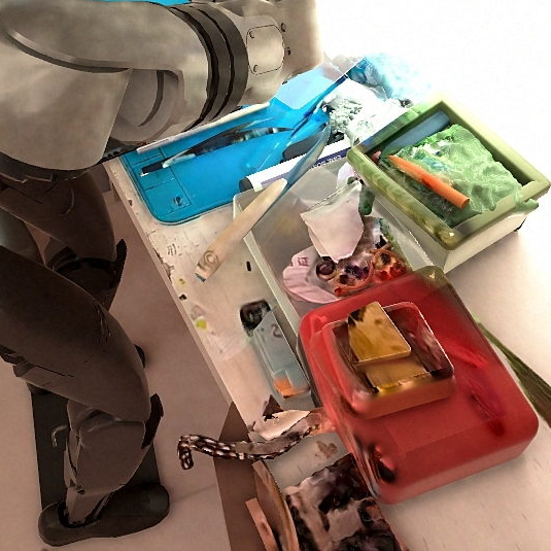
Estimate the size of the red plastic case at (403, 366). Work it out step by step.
Actual span ≈ 12.6 cm
Edge pixels: (360, 291), (466, 476)
Apparent span = √((466 − 360)² + (476 − 291)²) = 213 px
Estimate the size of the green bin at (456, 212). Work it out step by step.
Actual span ≈ 11.0 cm
Edge pixels: (398, 116), (503, 236)
Apparent span = √((503 − 398)² + (236 − 116)²) = 159 px
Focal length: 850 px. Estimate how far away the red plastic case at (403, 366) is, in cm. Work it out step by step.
Depth = focal length × actual span / apparent span = 850 × 12.6 / 213 = 50.3 cm
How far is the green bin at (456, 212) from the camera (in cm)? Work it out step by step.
Depth = focal length × actual span / apparent span = 850 × 11.0 / 159 = 58.8 cm
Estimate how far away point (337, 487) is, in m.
0.50
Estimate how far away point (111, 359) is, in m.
0.88
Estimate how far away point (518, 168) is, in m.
0.56
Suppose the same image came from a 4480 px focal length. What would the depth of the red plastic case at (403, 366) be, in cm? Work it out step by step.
Depth = focal length × actual span / apparent span = 4480 × 12.6 / 213 = 265.0 cm
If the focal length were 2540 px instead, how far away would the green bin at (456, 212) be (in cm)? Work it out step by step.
Depth = focal length × actual span / apparent span = 2540 × 11.0 / 159 = 175.7 cm
